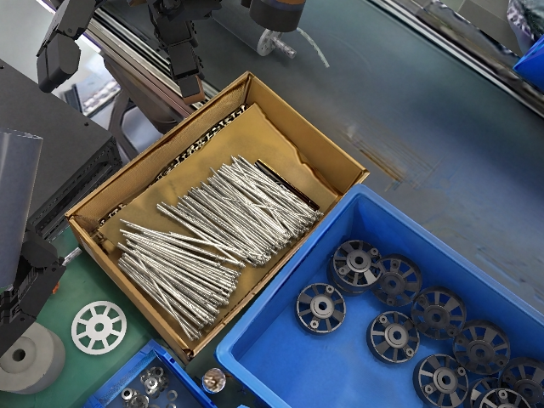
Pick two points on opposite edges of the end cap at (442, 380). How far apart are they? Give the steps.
Actual span: about 7.8 cm
Edge pixels: (413, 380), (468, 380)
Span in the image = 468 - 413 = 55 px
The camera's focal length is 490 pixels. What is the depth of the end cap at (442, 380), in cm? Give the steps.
Distance from the camera = focal length * actual span / span in the image = 490 * 7.8 / 55 = 69.5 cm
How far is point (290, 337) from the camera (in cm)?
71.0
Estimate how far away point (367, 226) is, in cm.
71.1
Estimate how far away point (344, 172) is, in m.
0.758
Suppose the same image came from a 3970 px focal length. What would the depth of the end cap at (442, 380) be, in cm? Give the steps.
Distance from the camera = focal length * actual span / span in the image = 3970 * 7.8 / 55 = 563.0 cm
